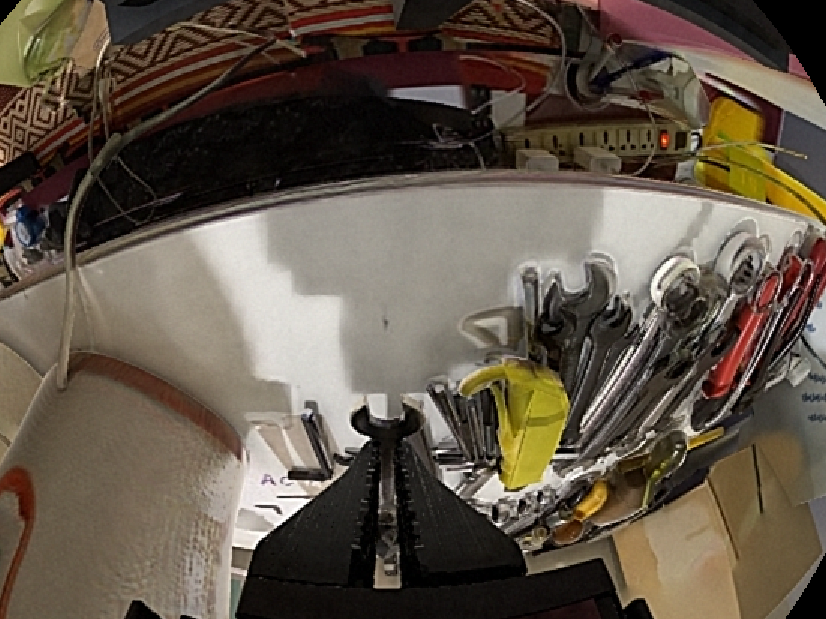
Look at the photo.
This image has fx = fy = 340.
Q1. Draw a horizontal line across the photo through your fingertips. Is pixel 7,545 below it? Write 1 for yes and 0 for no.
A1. 1

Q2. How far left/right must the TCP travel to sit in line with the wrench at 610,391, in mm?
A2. Right: 126 mm

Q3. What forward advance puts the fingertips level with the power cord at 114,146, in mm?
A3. ~28 mm

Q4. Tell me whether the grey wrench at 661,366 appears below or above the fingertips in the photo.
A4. Above

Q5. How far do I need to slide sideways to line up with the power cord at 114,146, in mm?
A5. Left: 127 mm

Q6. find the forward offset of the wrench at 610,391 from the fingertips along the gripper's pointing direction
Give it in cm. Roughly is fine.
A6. ~3 cm

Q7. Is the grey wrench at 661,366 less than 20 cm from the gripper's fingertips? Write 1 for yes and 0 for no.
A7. 1

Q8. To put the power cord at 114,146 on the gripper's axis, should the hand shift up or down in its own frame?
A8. Up

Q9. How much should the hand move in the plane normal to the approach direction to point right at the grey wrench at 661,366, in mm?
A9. Right: 139 mm and up: 26 mm

